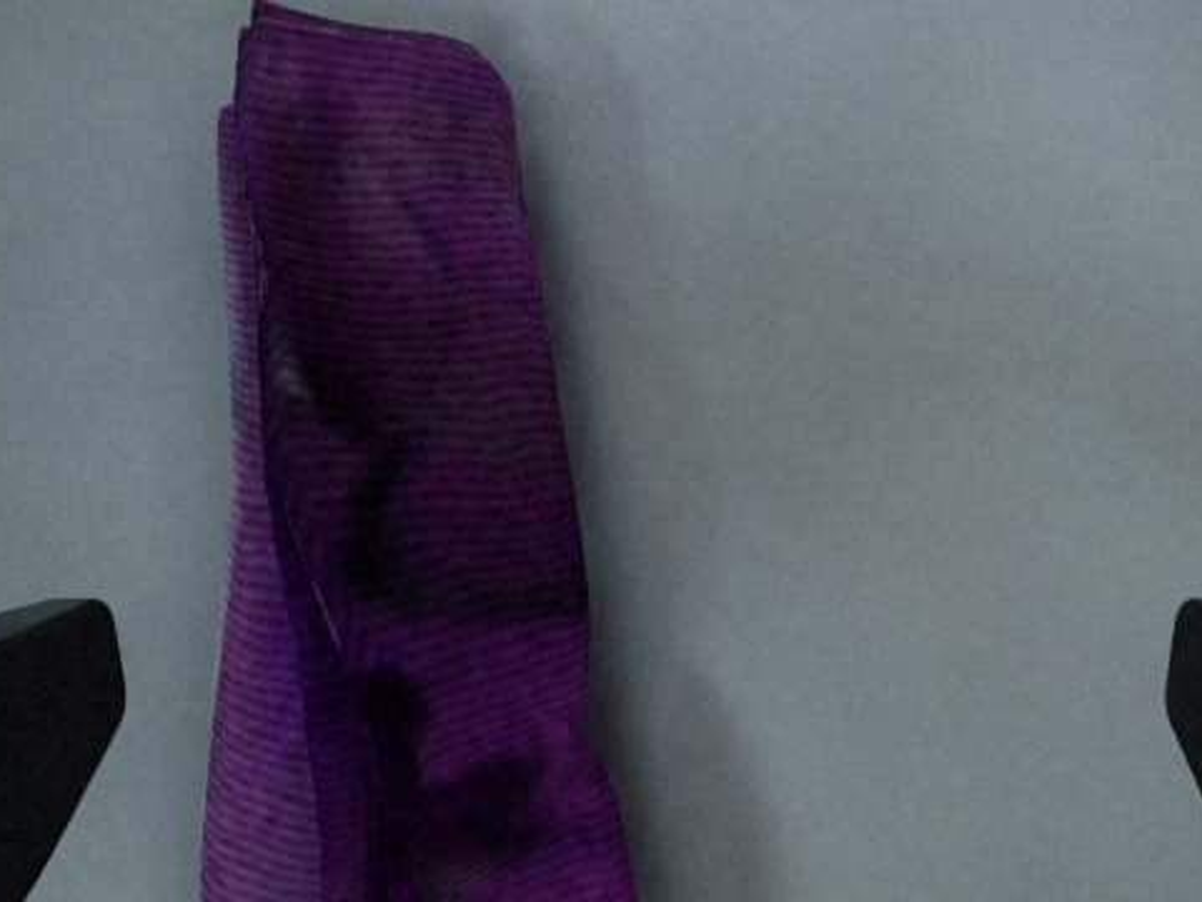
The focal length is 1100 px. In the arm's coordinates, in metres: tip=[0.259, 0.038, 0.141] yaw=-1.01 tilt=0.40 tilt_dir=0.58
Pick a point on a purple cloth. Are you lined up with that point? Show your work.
Purple cloth: pixel (351, 735)
Spot straight below the gripper: (668, 622)
Offset right in the image ≈ -0.038 m
Offset up in the image ≈ -0.012 m
Image right, in the arm's axes = (cos(yaw), sin(yaw)) = (cos(-1.01), sin(-1.01)) = (0.532, -0.847)
Image up, in the arm's axes = (-sin(yaw), cos(yaw)) = (0.847, 0.532)
Move = offset right * image right + offset up * image up = -0.038 * (0.532, -0.847) + (-0.012) * (0.847, 0.532) = (-0.030, 0.026) m
Goal = tip + move = (0.259, 0.038) + (-0.030, 0.026) = (0.229, 0.064) m
Distance to move = sqrt((-0.030)^2 + 0.026^2) = 0.040 m
Lined up (within 0.02 m)? 0.040 >= 0.02, so no
